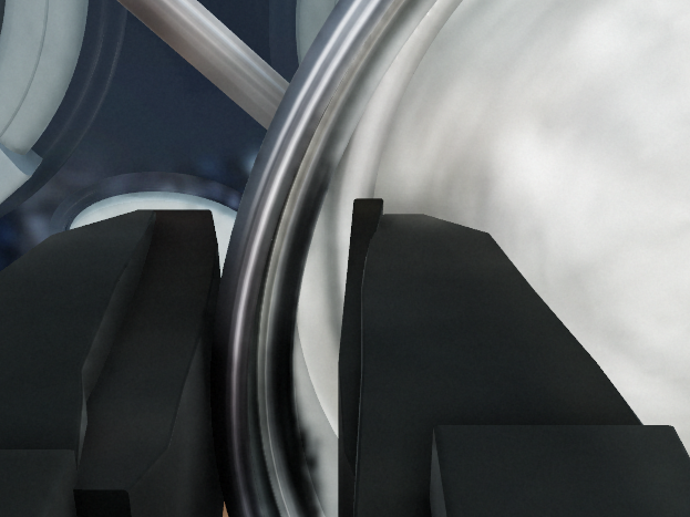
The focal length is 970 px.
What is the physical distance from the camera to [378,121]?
9.0 cm

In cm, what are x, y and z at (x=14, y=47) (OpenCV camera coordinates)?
(-4.5, -2.9, 13.1)

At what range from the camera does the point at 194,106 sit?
0.14m

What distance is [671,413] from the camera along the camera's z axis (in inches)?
4.29

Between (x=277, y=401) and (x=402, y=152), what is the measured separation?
0.101ft

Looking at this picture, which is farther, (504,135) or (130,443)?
(504,135)

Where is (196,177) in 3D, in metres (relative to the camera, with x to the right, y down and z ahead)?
(-0.023, -0.012, 0.150)

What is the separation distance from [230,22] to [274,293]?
0.271 ft

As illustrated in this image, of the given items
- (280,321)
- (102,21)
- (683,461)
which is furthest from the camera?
(102,21)

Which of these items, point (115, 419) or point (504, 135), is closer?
point (115, 419)

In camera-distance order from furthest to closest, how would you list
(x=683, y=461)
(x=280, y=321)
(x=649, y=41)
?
(x=649, y=41) > (x=280, y=321) > (x=683, y=461)

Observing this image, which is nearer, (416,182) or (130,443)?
(130,443)

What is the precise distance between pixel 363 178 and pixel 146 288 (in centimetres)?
2.9

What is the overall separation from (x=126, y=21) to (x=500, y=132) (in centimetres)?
6.9

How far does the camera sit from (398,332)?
5.9 centimetres

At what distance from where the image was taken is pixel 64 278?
0.06 meters

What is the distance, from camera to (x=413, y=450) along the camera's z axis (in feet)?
0.16

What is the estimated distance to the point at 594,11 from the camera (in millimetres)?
87

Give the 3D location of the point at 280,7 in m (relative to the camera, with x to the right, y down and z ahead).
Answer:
(-0.009, -0.036, 0.139)

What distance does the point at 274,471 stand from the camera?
7.4cm

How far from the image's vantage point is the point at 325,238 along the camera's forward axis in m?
0.09
